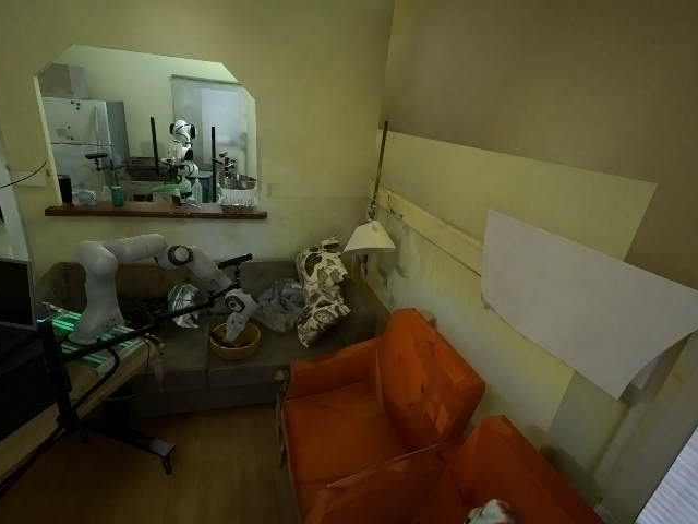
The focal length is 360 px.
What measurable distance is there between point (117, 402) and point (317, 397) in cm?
97.2

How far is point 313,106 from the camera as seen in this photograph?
2338 mm

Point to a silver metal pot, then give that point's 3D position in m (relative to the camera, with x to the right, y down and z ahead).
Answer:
[229,180], at (-0.788, -0.529, 2.310)

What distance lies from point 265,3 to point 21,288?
1.909 m

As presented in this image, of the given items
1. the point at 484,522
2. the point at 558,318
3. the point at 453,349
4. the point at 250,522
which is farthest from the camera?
the point at 250,522

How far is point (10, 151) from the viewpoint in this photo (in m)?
1.937

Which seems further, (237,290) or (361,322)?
(361,322)

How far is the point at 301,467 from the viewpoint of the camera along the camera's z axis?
141.6 cm

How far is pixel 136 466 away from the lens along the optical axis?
1.802 metres

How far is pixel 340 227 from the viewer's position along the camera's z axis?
2.741 meters

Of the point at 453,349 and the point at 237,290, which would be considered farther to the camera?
the point at 237,290

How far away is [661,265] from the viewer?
2.981 feet

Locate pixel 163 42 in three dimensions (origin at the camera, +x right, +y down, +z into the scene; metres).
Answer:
(-1.047, -1.229, 1.961)

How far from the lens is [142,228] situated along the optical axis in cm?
231.1

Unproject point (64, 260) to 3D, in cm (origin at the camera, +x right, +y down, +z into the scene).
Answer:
(-185.1, -0.9, 224.3)

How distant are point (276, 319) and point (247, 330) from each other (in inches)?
8.79

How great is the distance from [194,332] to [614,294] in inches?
82.73

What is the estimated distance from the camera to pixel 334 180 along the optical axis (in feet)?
8.460
